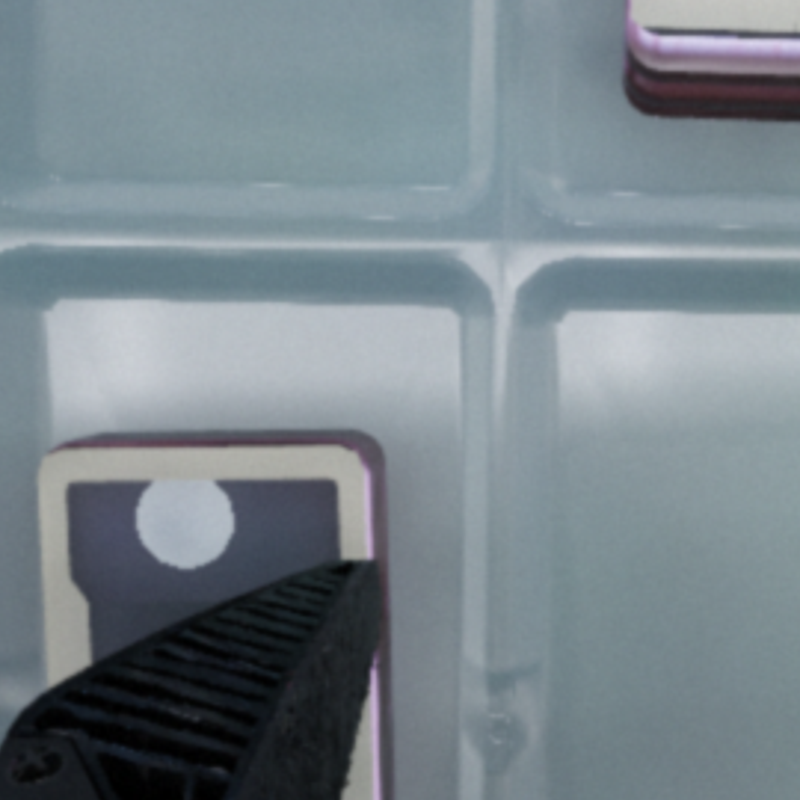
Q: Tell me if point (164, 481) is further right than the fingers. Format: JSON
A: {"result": false}
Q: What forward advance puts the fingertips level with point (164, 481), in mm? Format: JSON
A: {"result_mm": 27}
